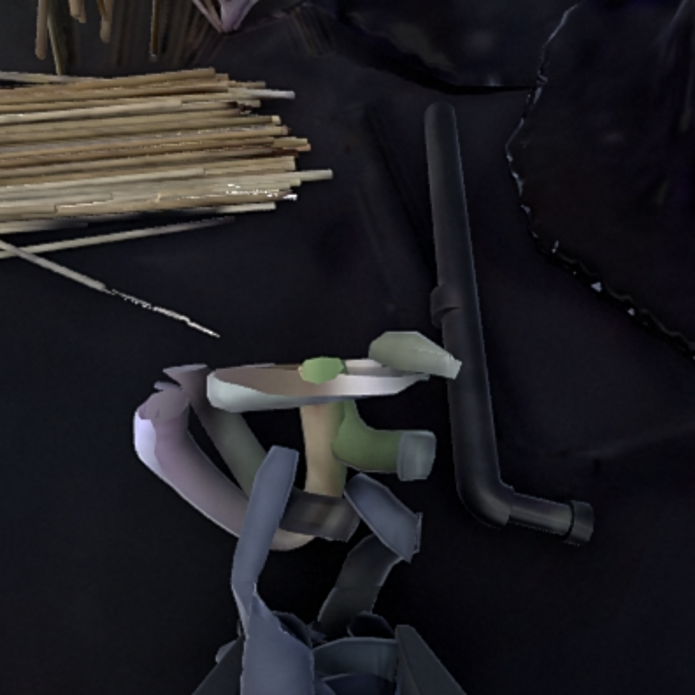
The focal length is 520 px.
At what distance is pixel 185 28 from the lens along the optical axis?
0.264 m

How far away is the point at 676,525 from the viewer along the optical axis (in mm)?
144

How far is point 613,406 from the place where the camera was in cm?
16.6

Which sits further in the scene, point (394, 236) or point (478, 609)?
point (394, 236)

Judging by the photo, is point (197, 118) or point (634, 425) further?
point (197, 118)

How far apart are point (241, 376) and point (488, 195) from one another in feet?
0.481

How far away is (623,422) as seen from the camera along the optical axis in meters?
0.163

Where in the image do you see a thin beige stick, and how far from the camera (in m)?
(262, 141), 0.211 m

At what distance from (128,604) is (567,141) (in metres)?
0.231

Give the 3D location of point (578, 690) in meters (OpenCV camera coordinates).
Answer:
(0.059, 0.088, 0.119)

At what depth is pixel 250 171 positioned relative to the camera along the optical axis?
209 millimetres

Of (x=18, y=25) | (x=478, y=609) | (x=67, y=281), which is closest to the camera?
(x=478, y=609)

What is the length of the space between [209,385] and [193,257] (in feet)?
0.312

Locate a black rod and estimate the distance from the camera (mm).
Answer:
(576, 518), 132 mm

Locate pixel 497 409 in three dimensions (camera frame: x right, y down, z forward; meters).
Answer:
(0.048, 0.021, 0.163)

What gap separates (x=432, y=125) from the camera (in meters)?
0.218

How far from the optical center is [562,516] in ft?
0.440

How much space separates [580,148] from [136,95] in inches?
6.93

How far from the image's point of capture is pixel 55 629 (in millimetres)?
123
